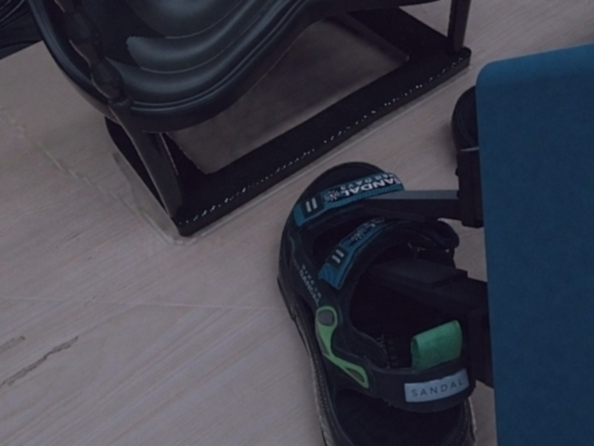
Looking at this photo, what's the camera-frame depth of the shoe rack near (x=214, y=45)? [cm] Around 32.0 centimeters.
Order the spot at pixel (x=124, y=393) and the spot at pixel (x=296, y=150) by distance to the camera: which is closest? The spot at pixel (x=124, y=393).
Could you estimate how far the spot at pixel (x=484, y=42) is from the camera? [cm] Around 45.5 centimeters.
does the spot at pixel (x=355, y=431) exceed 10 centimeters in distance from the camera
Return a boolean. True
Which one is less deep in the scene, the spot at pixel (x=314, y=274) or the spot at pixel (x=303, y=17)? The spot at pixel (x=314, y=274).
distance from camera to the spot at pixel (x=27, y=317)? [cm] Around 34.6 centimeters.
